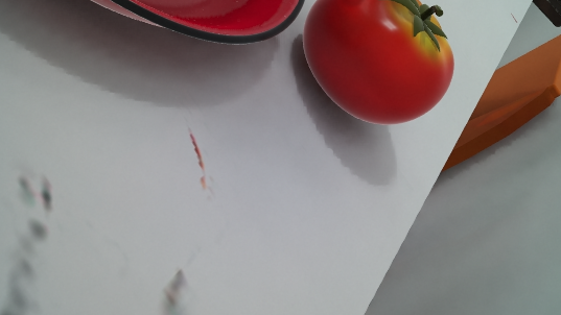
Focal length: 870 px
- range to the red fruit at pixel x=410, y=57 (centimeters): 38
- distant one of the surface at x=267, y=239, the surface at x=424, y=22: surface at x=424, y=22
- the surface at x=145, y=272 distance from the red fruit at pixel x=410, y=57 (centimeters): 17
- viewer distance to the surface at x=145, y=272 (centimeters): 26
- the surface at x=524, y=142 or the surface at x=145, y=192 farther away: surface at x=524, y=142
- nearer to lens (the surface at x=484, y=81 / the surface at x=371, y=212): surface at x=371, y=212
